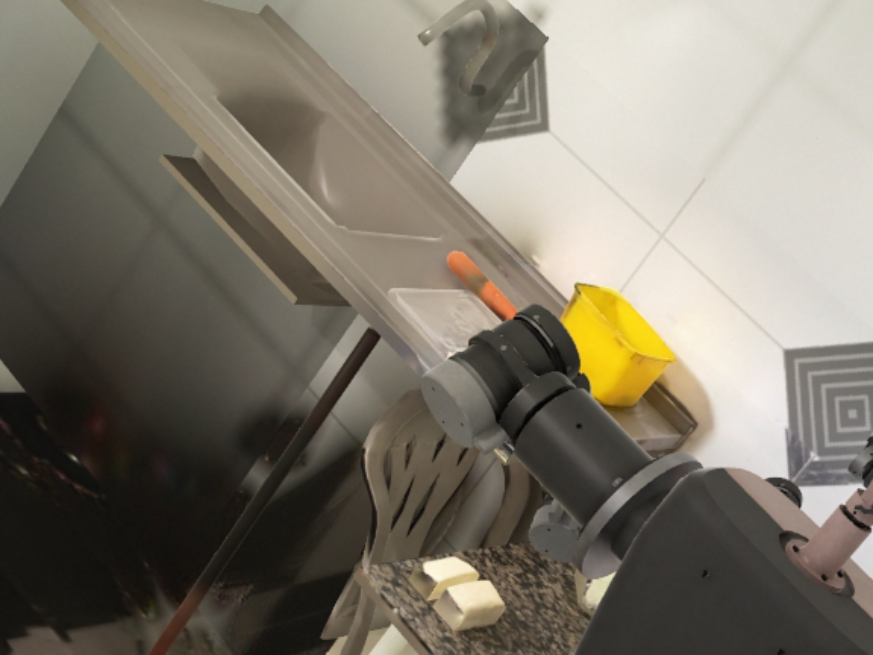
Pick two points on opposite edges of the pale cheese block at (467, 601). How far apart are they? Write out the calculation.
Real size ≈ 6.0 cm
Edge pixels: (464, 582), (472, 627)
Size in pixels = √((472 − 464)² + (627 − 582)²) = 46 px
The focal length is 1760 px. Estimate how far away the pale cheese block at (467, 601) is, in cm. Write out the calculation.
Distance = focal length × real size ÷ size in pixels = 1760 × 6.0 ÷ 46 = 229.6 cm
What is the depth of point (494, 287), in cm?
282.3
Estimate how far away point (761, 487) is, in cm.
178.9
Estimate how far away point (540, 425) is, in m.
1.815
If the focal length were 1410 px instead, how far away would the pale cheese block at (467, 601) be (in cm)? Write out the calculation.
Distance = focal length × real size ÷ size in pixels = 1410 × 6.0 ÷ 46 = 183.9 cm
